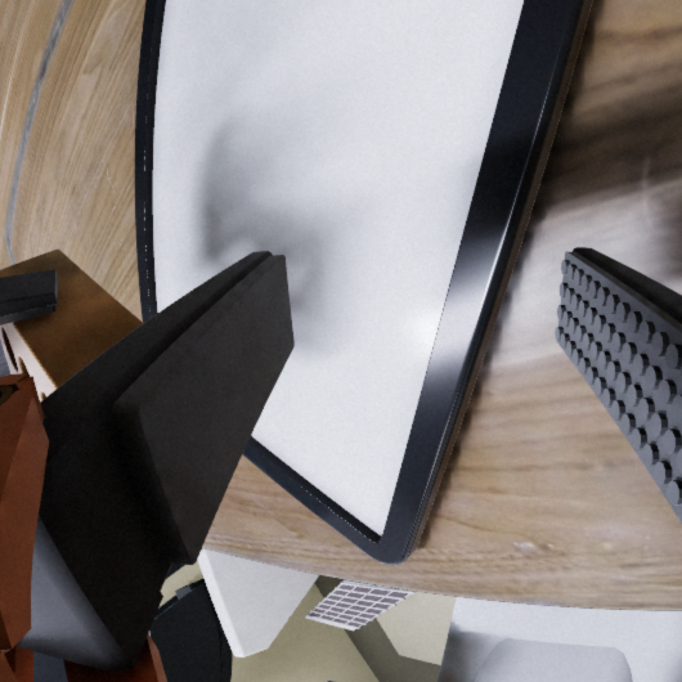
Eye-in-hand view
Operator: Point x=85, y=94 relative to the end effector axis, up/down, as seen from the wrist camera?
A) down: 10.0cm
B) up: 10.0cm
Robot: B
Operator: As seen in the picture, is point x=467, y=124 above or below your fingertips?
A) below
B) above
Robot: B
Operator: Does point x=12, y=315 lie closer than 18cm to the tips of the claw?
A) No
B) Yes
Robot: B
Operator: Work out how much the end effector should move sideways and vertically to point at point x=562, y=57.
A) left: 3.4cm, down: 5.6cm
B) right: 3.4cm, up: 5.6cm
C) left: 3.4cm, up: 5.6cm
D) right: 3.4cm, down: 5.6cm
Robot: B
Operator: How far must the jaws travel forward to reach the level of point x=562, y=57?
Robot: 2.1cm.
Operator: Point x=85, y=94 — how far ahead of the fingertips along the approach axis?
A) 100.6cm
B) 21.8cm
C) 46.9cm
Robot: B
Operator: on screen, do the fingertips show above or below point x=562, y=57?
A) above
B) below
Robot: B
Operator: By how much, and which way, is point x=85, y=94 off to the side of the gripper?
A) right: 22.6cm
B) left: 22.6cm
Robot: B
